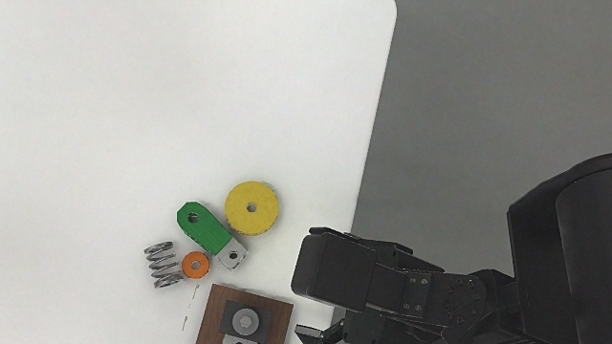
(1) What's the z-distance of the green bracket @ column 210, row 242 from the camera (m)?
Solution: 0.708 m.
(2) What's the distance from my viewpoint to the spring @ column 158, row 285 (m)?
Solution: 0.692 m.
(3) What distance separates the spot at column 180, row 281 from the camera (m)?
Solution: 0.714 m.
